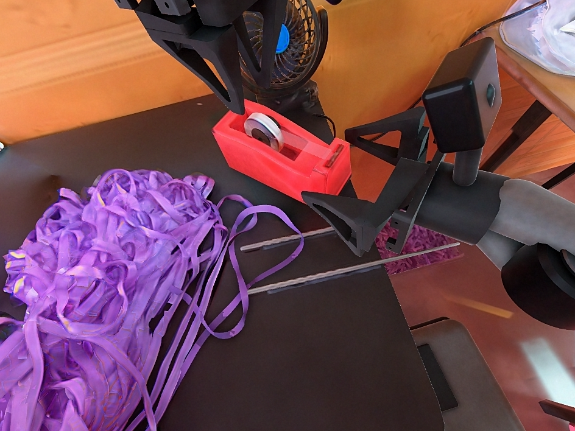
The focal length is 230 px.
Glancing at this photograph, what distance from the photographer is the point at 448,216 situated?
0.565 ft

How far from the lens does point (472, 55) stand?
115 millimetres

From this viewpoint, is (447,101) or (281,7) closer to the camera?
(447,101)

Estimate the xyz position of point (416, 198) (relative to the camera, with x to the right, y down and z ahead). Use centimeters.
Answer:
(9.3, -1.2, 16.5)

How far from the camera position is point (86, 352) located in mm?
214

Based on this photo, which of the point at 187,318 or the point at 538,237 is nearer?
the point at 538,237

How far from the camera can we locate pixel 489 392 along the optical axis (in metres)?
0.588

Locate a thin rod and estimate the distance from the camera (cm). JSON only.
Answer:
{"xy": [242, 248], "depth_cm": 26.3}

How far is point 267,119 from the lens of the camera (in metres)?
0.244

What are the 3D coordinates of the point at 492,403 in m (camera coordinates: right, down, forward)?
(0.526, 0.482, 0.578)

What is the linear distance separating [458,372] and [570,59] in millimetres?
710

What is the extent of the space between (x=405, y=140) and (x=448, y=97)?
0.120 meters

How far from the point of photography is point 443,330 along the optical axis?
0.670 metres

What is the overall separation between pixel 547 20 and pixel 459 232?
16.18 inches

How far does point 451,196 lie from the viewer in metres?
0.168

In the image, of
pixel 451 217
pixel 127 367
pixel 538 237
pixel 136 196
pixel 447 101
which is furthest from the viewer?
pixel 136 196

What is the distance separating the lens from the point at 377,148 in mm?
256
